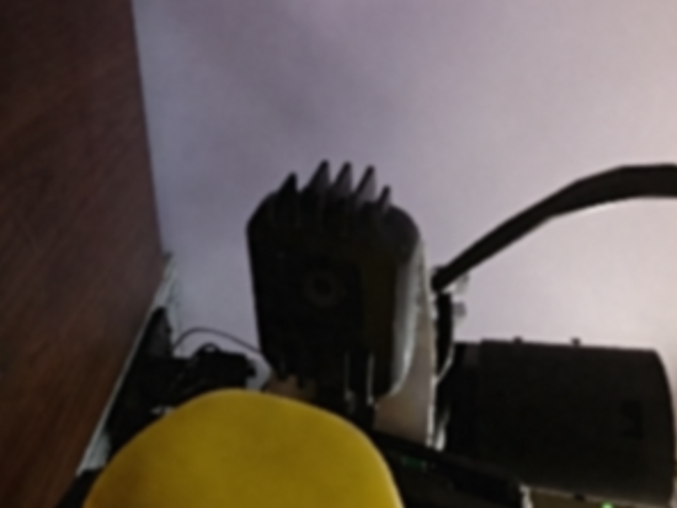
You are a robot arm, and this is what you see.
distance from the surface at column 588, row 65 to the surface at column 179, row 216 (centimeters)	52
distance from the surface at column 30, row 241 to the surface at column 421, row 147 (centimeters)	48
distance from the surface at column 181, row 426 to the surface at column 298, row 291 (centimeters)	7
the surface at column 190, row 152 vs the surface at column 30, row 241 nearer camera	surface at column 30, row 241
